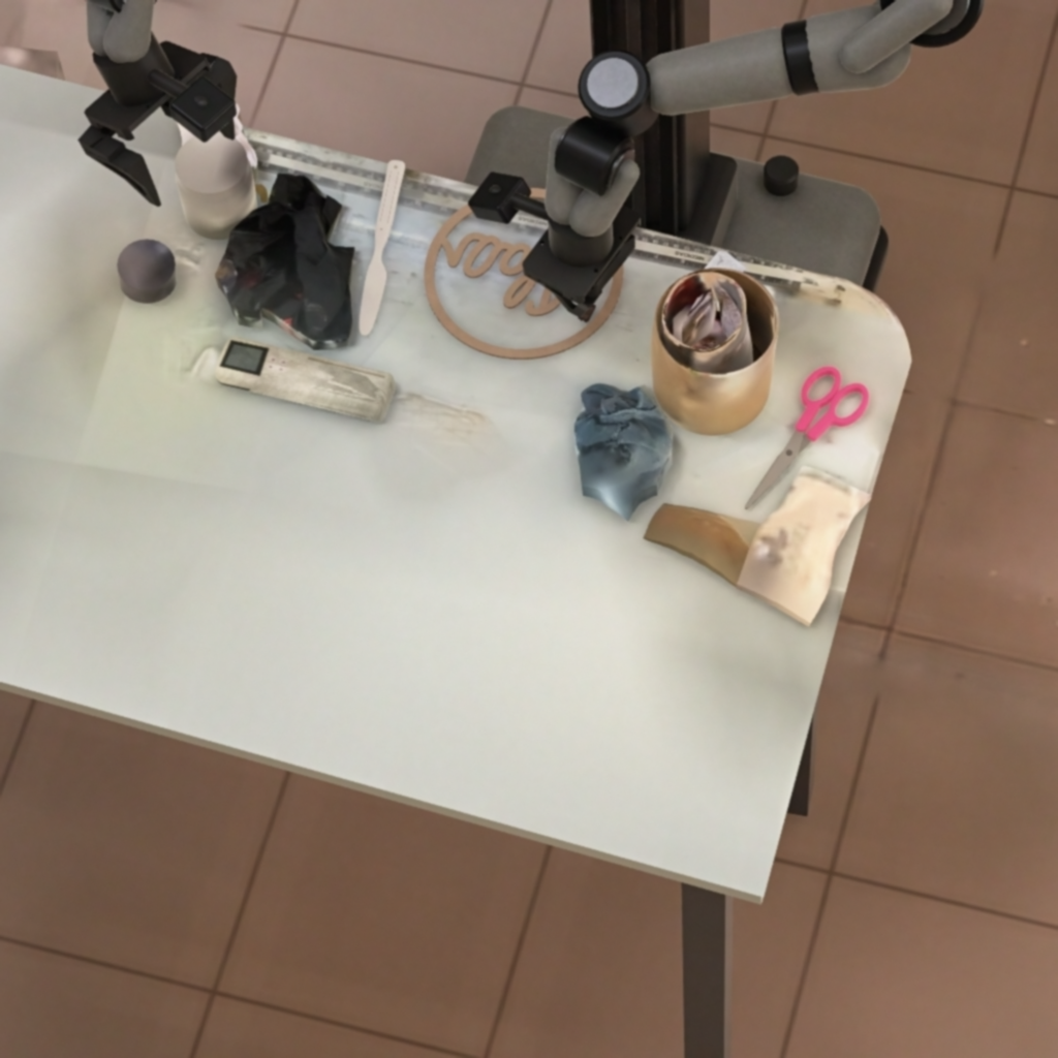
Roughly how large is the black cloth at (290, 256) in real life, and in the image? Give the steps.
Physical size: about 12.0 cm
Edges: (229, 236), (351, 276)
Size in pixels = sqrt((351 - 229)^2 + (276 - 236)^2) = 128 px
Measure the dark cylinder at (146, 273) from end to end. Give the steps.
Physical size: about 6.0 cm
Edges: (143, 239), (150, 303)
Size in pixels = sqrt((150 - 143)^2 + (303 - 239)^2) = 64 px
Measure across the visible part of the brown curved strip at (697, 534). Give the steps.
Physical size: about 9.3 cm
Edges: (652, 517), (746, 554)
Size in pixels = sqrt((746 - 652)^2 + (554 - 517)^2) = 101 px
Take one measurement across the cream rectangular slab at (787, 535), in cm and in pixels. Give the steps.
Physical size: about 7.2 cm
Edges: (761, 523), (833, 557)
Size in pixels = sqrt((833 - 761)^2 + (557 - 523)^2) = 80 px
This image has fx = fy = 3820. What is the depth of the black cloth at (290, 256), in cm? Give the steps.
Depth = focal length * physical size / size in pixels = 3820 * 12.0 / 128 = 358.1 cm
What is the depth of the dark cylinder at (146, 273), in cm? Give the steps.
Depth = focal length * physical size / size in pixels = 3820 * 6.0 / 64 = 358.1 cm
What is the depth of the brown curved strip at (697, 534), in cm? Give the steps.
Depth = focal length * physical size / size in pixels = 3820 * 9.3 / 101 = 351.7 cm
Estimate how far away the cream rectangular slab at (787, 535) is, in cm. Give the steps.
Depth = focal length * physical size / size in pixels = 3820 * 7.2 / 80 = 343.8 cm
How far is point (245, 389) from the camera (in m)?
3.496
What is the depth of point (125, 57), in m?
3.251
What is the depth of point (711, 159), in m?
4.256
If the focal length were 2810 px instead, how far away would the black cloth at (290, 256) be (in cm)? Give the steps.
Depth = focal length * physical size / size in pixels = 2810 * 12.0 / 128 = 263.4 cm
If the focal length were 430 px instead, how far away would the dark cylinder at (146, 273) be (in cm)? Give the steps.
Depth = focal length * physical size / size in pixels = 430 * 6.0 / 64 = 40.3 cm
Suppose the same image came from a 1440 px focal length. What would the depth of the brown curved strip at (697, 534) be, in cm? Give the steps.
Depth = focal length * physical size / size in pixels = 1440 * 9.3 / 101 = 132.6 cm
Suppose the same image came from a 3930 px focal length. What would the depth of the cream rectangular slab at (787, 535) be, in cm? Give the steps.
Depth = focal length * physical size / size in pixels = 3930 * 7.2 / 80 = 353.7 cm
